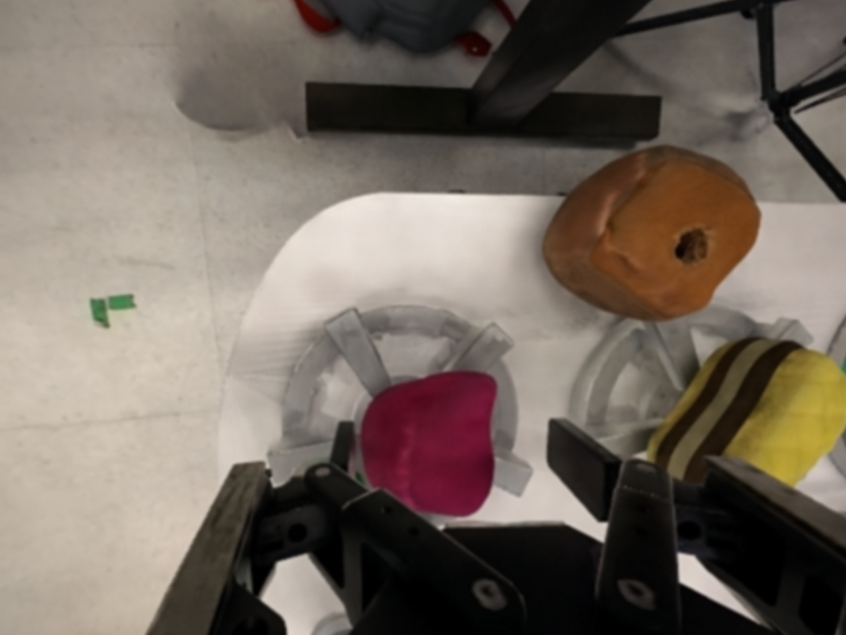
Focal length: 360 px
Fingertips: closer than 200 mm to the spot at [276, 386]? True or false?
true

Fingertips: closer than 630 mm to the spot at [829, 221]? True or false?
true

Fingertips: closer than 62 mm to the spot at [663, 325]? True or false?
false

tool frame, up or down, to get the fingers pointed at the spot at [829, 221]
up

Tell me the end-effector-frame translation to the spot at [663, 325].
right: 117 mm, up: 44 mm, forward: 28 mm

